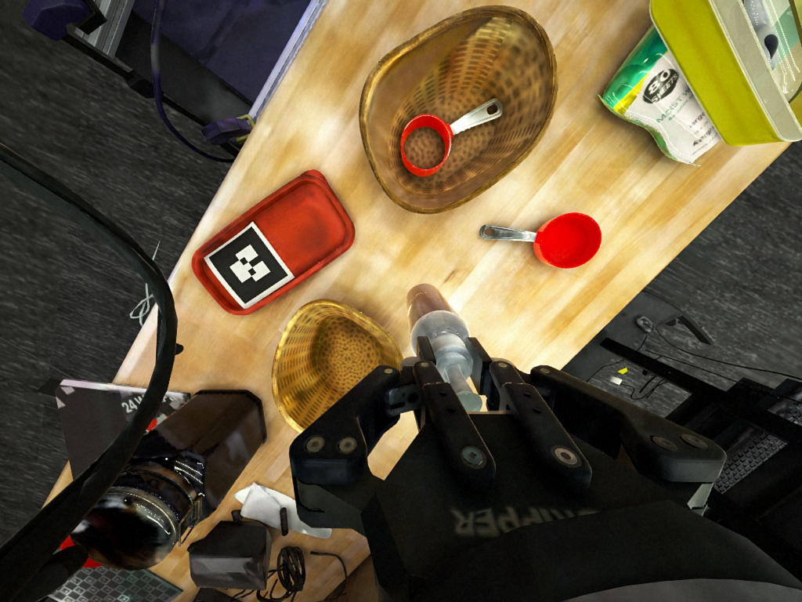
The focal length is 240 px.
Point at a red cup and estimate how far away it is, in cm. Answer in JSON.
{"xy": [475, 117], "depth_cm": 28.9}
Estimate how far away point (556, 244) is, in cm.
35.0
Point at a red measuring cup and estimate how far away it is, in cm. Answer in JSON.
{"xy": [580, 243], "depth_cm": 34.2}
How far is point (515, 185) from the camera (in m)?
0.34
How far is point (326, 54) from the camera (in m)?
0.30
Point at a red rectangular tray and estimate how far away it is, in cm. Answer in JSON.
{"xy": [309, 233], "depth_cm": 35.0}
